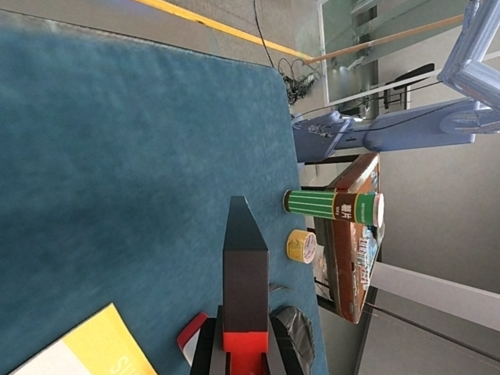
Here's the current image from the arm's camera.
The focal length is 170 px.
Which direction and how far sideways to align the fingertips with the yellow tape roll located at [298, 240]?
[a] 18 centimeters right [b] 18 centimeters left
a
Left or right of the gripper: the green cylindrical can located at [318, 202]?
[a] right [b] left
a
Along the approach axis only, how far from the fingertips to the yellow tape roll located at [298, 240]?
[a] 10 centimeters [b] 25 centimeters [c] 16 centimeters [d] 40 centimeters
d
On the wrist camera, does the arm need to shift up or down to be pointed dead at the green cylindrical can located at [318, 202]?
[a] down [b] up
b
Tell me how far into the scene the green cylindrical can located at [318, 202] sits, measured from the camera.
[a] 41 centimeters [b] 20 centimeters
a
